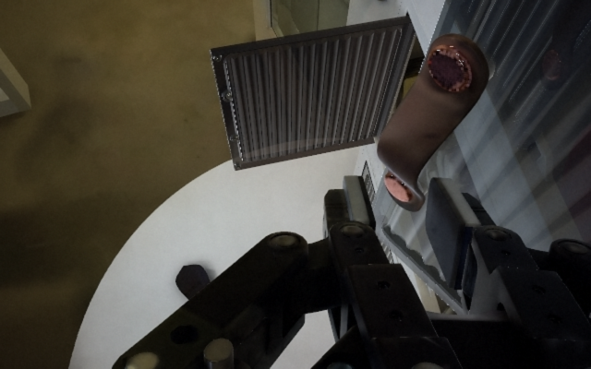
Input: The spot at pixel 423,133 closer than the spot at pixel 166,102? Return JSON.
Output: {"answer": true}
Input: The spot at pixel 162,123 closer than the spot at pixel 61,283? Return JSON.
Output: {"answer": false}
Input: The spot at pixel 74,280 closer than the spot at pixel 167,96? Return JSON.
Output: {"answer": true}
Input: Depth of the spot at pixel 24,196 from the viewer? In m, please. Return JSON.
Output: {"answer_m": 1.72}
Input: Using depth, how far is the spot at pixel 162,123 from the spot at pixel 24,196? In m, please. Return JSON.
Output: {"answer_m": 0.57}
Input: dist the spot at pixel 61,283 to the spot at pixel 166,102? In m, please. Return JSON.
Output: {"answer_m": 0.80}
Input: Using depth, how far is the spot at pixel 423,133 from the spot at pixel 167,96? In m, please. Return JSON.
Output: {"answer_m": 1.91}
